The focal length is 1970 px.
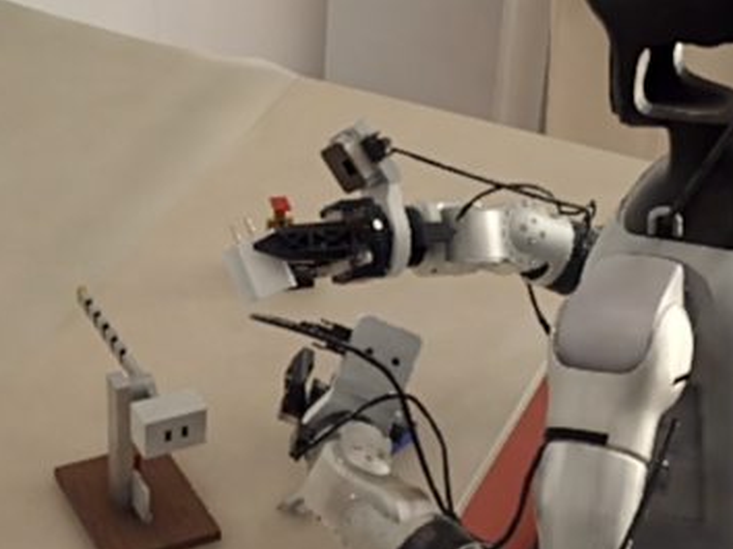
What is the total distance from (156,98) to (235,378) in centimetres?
49.8

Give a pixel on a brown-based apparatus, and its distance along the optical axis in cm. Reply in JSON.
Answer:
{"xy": [119, 521], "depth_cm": 147.4}

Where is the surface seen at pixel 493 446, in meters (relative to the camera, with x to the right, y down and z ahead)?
(0.103, 0.139, 1.595)

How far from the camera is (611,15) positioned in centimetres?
123.5

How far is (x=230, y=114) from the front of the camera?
2025 mm

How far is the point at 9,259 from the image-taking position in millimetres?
1786

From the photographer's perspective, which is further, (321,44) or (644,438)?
(321,44)

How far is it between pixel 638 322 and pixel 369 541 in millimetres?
227

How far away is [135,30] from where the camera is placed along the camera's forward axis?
2678 millimetres

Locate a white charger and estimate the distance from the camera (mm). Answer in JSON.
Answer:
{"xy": [247, 276], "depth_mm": 1445}

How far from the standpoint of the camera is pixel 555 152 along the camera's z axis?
6.581ft

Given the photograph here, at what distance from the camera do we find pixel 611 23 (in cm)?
123.8

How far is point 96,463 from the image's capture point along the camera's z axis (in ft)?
5.02

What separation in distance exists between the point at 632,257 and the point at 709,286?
5.2 cm

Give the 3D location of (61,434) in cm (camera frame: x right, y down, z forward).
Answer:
(-24.6, 12.8, 157.8)

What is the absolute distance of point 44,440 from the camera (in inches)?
61.81

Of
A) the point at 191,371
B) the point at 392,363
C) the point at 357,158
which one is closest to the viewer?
the point at 392,363

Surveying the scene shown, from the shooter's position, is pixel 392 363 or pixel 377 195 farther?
pixel 377 195

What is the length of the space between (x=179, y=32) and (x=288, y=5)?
0.39 m
